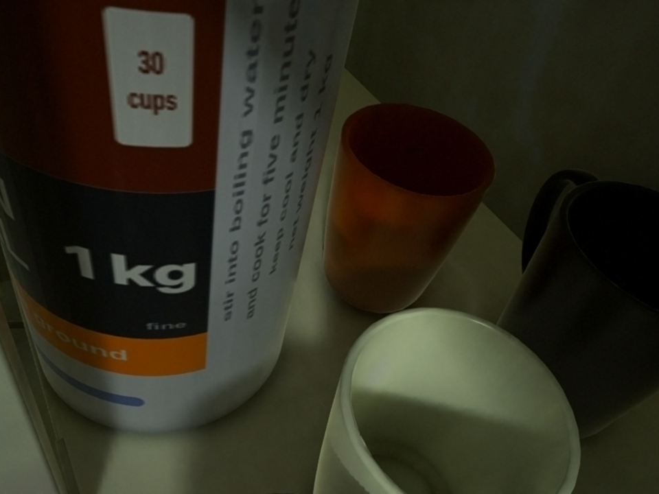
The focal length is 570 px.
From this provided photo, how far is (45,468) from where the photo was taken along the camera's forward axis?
166 millimetres

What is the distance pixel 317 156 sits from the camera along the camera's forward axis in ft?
0.638

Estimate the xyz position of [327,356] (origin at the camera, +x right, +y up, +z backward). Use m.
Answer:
(-0.001, -0.059, -0.307)

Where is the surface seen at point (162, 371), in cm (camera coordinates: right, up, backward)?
(-6.6, -4.9, -22.3)

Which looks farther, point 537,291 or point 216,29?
point 537,291

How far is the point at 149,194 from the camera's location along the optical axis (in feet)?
0.516

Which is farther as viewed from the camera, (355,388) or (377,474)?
(355,388)

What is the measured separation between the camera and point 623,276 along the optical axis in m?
0.302

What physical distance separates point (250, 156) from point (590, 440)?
251 millimetres

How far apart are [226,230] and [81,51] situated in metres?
0.068

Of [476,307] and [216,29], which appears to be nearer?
[216,29]

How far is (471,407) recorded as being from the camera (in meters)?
0.234

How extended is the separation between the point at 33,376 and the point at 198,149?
2.106 feet

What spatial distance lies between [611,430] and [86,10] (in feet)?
1.042

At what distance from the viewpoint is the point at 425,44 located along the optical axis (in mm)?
436

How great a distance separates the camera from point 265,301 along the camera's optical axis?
225 millimetres

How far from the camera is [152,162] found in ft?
0.490
